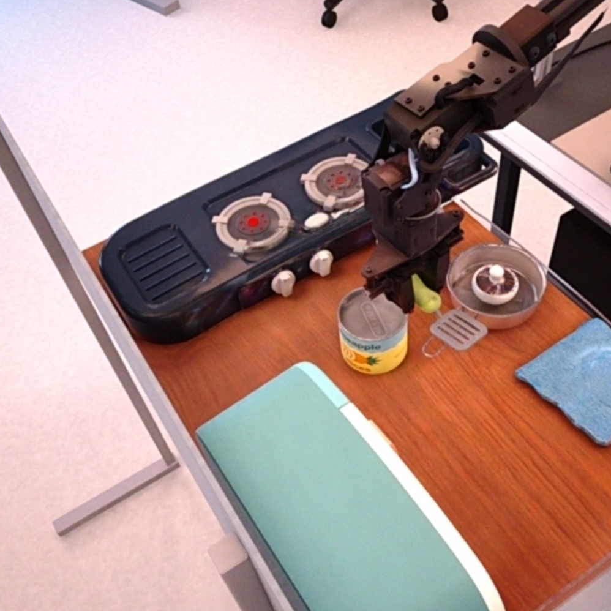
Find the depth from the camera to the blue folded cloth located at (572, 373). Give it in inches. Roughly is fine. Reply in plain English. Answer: That's 26 inches.
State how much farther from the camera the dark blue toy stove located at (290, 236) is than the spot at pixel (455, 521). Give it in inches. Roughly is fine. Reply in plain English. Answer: It's 7 inches farther away.
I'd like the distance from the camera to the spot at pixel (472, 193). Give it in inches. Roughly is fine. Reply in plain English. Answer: Roughly 74 inches.
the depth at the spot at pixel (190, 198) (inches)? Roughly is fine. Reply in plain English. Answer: Its depth is about 32 inches.
